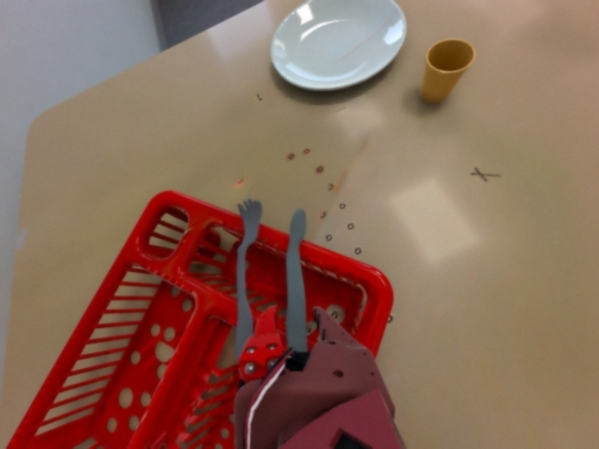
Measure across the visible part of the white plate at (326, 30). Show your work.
Physical size ≈ 19.4 cm
Edge pixels: (271, 45), (402, 45)
Size in the image = 402 − 271 = 131 px
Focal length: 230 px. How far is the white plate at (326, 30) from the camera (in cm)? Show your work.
Depth = focal length × physical size ÷ size in the image = 230 × 19.4 ÷ 131 = 34.1 cm
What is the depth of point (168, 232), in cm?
32.3
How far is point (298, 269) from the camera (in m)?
0.20
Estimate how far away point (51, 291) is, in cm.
33.3
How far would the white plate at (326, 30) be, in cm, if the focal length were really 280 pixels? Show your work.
Depth = focal length × physical size ÷ size in the image = 280 × 19.4 ÷ 131 = 41.5 cm
